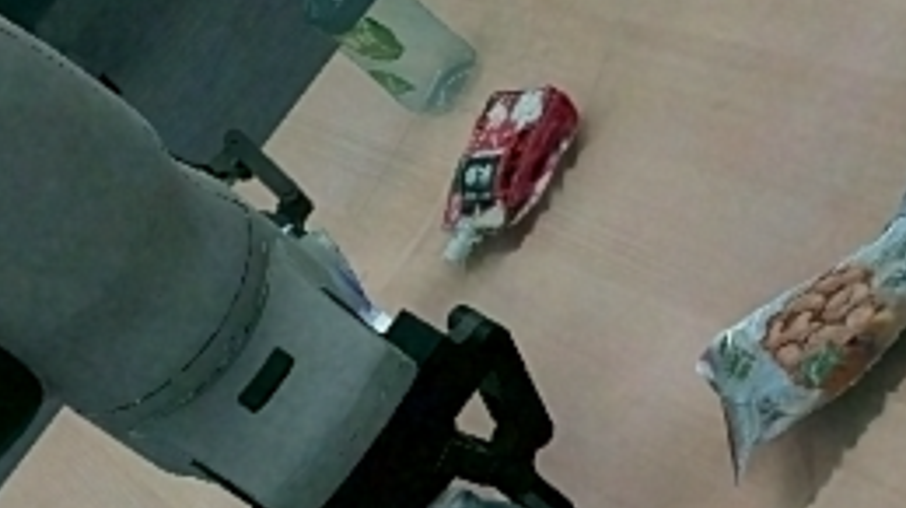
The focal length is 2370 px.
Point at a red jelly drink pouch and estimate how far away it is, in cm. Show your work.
Pixel: (505, 159)
Opposite edges: (461, 241), (550, 84)
Apparent size = √((550 - 461)² + (241 - 84)²) = 180 px
True size ≈ 12.1 cm
Depth = focal length · true size / apparent size = 2370 · 12.1 / 180 = 159.3 cm
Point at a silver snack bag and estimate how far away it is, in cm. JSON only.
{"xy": [900, 271], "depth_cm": 120.0}
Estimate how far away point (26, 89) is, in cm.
68.4
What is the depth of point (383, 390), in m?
0.734
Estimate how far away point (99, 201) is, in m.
0.700
